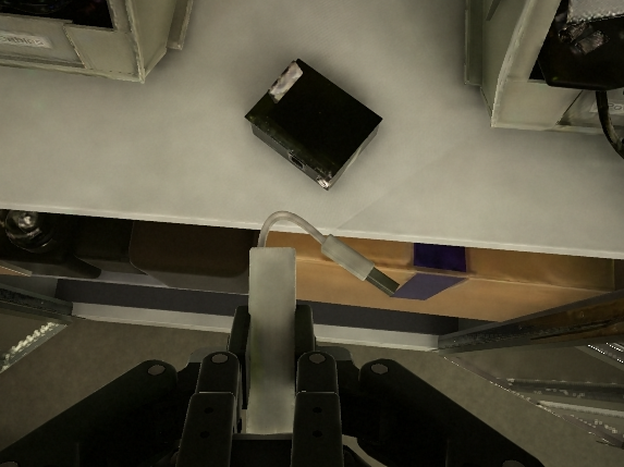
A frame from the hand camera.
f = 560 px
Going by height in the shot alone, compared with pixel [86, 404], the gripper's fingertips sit higher.
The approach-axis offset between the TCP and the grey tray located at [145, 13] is 9 inches.
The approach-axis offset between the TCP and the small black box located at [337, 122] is 8 inches.
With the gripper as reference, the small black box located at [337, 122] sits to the right.
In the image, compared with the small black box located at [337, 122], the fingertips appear lower.
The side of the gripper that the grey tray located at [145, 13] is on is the left.
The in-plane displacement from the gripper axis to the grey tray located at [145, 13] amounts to 4 inches to the left and 5 inches up.
